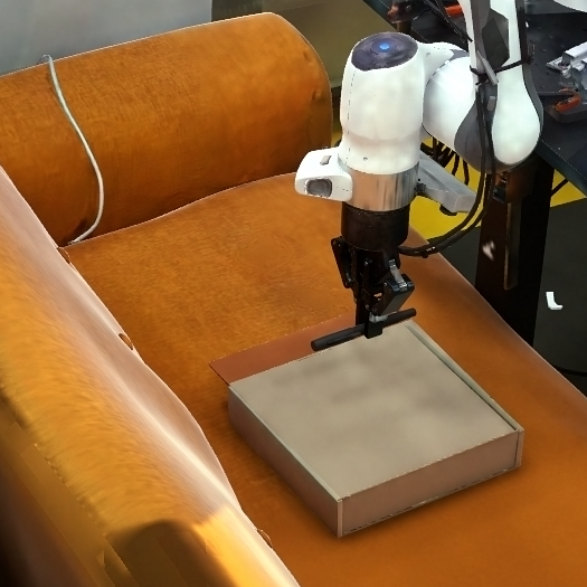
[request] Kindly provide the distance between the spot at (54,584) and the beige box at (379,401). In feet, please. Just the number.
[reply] 2.4
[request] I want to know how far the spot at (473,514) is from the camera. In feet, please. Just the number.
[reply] 8.7
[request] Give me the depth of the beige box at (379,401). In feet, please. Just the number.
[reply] 9.0
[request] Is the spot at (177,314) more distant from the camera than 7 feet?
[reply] yes
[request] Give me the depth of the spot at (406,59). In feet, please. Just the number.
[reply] 8.3
